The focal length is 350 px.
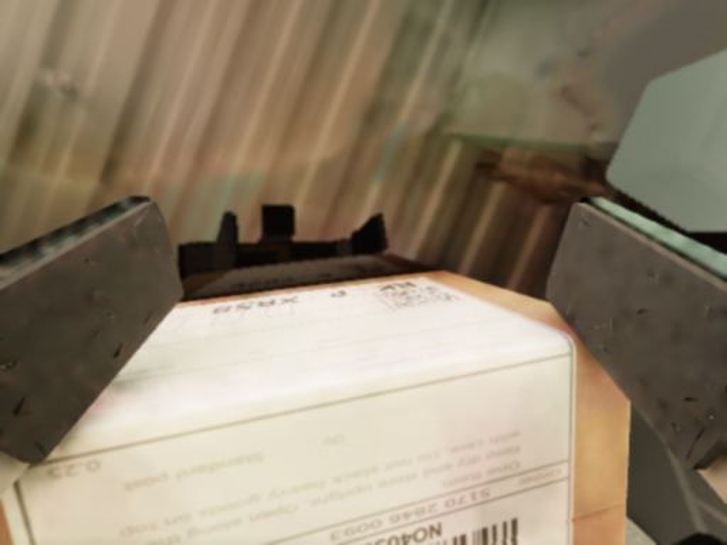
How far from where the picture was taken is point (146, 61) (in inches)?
4.85

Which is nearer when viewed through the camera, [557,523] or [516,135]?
[557,523]

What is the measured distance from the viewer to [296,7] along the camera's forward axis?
0.431ft

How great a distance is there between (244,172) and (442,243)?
0.292 feet

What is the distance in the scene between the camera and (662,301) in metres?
0.050

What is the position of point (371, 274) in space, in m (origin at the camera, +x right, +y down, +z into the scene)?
(0.003, 0.001, 0.153)

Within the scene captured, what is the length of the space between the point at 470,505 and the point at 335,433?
0.034 meters

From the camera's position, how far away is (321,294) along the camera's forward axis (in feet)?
0.425

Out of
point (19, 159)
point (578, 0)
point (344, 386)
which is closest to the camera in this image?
point (344, 386)

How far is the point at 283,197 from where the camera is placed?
0.140 metres

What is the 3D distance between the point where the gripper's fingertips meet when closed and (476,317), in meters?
0.034

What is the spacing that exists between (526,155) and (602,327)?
0.121 meters

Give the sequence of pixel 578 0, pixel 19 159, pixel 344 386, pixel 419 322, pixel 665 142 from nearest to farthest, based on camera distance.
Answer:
1. pixel 344 386
2. pixel 419 322
3. pixel 19 159
4. pixel 578 0
5. pixel 665 142

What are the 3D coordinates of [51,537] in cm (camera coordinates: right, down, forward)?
(-4.8, 4.1, 5.4)

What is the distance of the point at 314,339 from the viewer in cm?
8.2

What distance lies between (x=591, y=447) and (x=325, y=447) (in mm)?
59

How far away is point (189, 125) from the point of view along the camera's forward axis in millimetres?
129

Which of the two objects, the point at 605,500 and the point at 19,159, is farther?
the point at 19,159

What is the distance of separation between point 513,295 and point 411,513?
6.7 cm

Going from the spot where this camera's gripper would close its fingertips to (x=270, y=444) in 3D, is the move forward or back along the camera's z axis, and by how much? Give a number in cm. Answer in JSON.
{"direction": "back", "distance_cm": 2.0}

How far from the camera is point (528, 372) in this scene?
6.9 centimetres

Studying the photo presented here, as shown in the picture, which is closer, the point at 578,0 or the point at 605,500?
the point at 605,500

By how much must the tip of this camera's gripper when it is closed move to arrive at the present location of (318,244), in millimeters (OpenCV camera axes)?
(-19, -7, 67)

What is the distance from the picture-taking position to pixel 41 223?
0.405 feet

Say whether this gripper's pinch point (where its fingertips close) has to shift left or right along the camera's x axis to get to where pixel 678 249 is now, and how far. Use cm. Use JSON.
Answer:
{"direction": "right", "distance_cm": 4.6}

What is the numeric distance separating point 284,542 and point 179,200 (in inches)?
4.60

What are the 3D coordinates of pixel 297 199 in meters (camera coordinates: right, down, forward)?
(-0.027, -0.030, 0.141)
